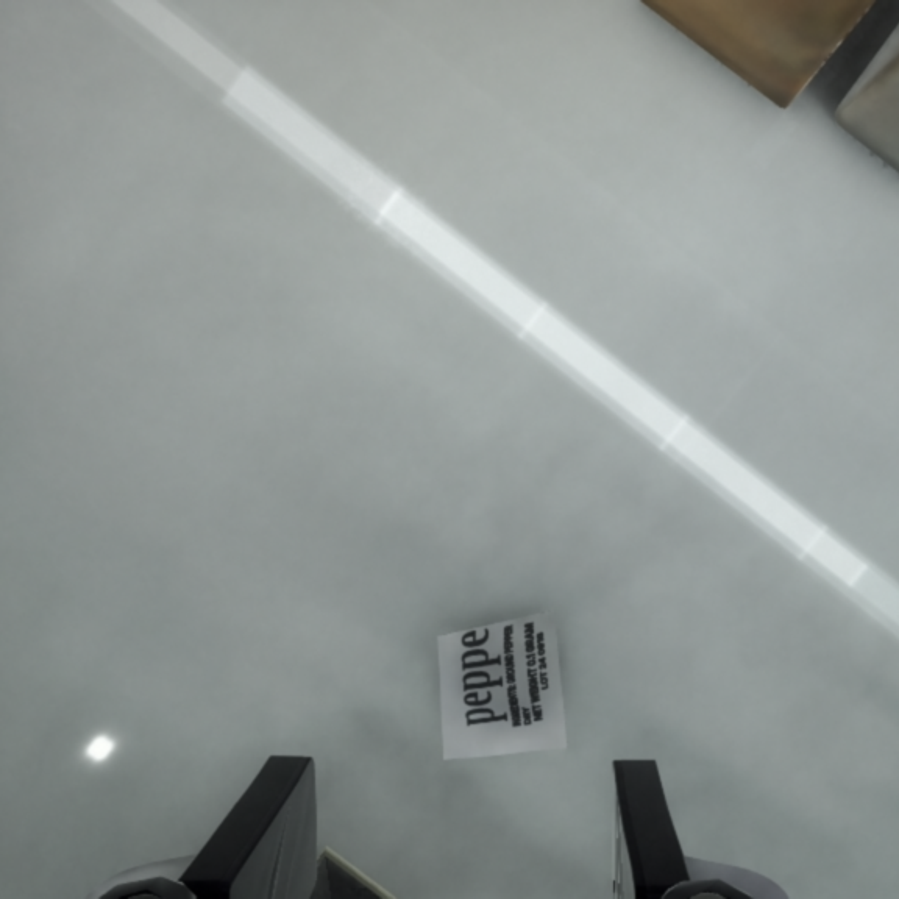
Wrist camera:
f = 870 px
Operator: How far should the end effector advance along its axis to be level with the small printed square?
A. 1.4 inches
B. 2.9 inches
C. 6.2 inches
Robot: A. 1.4 inches
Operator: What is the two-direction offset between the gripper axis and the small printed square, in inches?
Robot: Right 0.0 inches; up 0.3 inches.
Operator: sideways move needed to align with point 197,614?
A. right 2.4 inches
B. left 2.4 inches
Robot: B. left 2.4 inches
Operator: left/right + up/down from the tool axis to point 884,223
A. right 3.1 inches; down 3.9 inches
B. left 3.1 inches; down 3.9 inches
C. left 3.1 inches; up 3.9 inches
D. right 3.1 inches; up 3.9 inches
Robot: D. right 3.1 inches; up 3.9 inches
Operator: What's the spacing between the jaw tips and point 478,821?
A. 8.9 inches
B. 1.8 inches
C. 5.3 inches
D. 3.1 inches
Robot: B. 1.8 inches
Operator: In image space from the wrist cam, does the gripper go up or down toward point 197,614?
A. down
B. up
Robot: B. up
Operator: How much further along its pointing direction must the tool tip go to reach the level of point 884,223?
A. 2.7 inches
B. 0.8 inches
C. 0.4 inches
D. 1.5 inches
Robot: D. 1.5 inches
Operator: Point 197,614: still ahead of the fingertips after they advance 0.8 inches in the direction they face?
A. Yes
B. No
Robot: A. Yes
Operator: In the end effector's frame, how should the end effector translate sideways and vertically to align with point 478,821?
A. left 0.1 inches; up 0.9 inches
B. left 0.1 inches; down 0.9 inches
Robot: B. left 0.1 inches; down 0.9 inches
